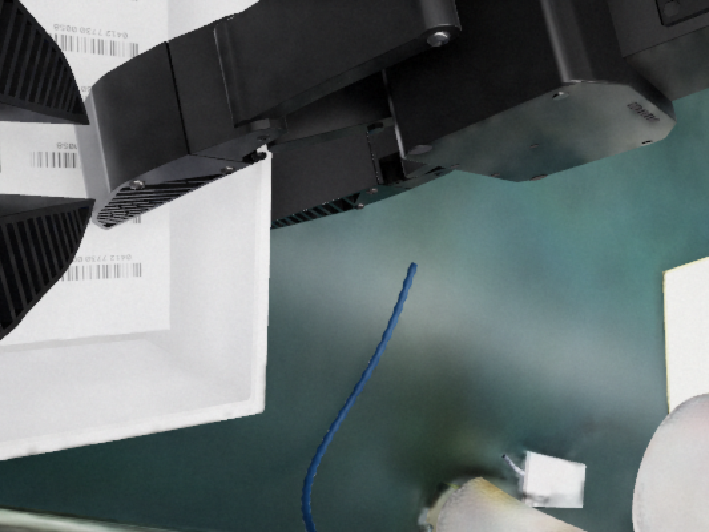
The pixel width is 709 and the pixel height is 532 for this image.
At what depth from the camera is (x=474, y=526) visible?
339mm

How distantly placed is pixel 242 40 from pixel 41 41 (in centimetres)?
4.0

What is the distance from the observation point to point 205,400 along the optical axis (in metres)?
0.22

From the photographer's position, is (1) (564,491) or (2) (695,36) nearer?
(2) (695,36)

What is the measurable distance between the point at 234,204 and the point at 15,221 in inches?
3.31

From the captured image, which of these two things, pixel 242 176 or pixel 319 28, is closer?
pixel 319 28

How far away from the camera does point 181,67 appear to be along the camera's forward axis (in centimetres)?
16.8

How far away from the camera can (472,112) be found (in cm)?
14.2

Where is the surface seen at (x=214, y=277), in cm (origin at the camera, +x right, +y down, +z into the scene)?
(-4.4, 0.4, 23.6)

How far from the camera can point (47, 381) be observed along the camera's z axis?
23.1 cm

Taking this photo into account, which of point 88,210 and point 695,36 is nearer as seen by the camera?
point 695,36

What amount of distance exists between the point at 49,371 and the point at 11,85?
0.12 meters

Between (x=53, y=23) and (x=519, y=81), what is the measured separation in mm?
142

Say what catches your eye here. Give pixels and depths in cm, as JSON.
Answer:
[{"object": "small white slab", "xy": [546, 475], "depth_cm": 42.0}]

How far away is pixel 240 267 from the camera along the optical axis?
8.73 inches

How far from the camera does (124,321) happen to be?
23.3 centimetres

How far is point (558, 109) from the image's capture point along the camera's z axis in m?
0.14

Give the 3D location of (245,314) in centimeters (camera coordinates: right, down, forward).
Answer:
(-3.2, 1.4, 22.0)
